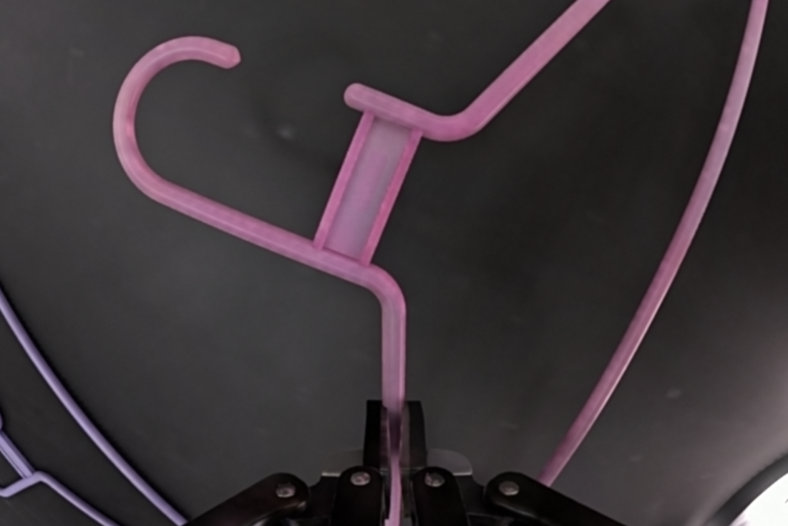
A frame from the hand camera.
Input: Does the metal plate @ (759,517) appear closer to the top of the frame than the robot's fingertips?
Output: No.
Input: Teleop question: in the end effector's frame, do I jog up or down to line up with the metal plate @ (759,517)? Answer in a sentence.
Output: Shift down.
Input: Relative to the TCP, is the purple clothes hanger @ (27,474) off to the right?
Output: No.
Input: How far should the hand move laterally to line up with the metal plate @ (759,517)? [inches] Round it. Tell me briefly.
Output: About 12 inches to the right.
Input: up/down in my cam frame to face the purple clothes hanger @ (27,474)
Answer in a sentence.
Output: Move the hand down.
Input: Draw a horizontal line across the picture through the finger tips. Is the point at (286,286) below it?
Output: No.
